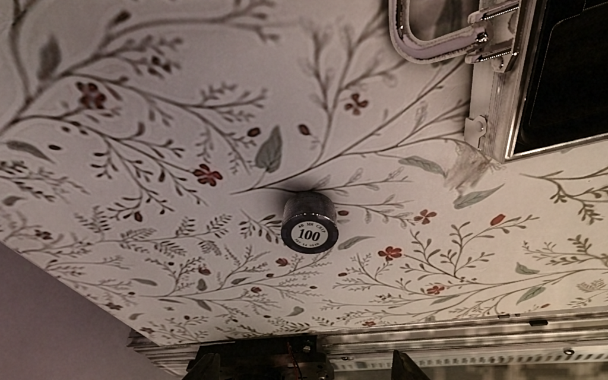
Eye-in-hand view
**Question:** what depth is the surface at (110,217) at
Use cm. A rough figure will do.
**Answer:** The surface at (110,217) sits about 18 centimeters away.

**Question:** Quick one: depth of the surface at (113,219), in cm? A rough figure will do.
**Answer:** I'd say 18 centimeters.

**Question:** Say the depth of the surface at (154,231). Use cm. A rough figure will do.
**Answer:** Estimated at 19 centimeters.

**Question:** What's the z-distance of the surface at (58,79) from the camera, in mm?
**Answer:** 122 millimeters from the camera.

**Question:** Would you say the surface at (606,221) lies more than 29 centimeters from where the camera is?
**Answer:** Nope

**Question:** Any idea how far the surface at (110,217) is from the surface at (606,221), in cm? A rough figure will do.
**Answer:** Estimated: 39 centimeters.

